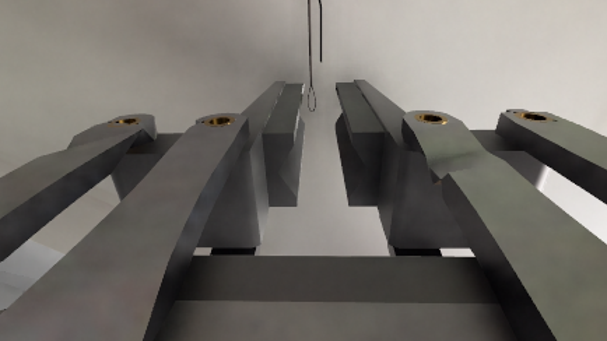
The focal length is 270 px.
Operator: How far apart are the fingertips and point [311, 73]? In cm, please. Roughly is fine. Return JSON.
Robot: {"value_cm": 2}
